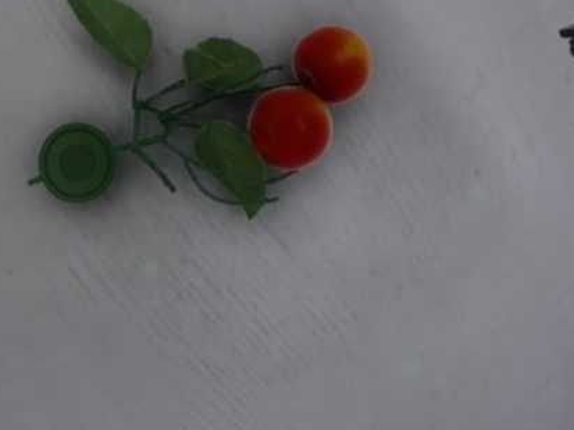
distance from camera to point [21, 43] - 11.1 centimeters
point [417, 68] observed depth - 14.0 centimeters
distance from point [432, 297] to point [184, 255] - 8.9 centimeters
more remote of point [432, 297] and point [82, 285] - point [432, 297]
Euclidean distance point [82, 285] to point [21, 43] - 8.1 centimeters
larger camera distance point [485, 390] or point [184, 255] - point [485, 390]
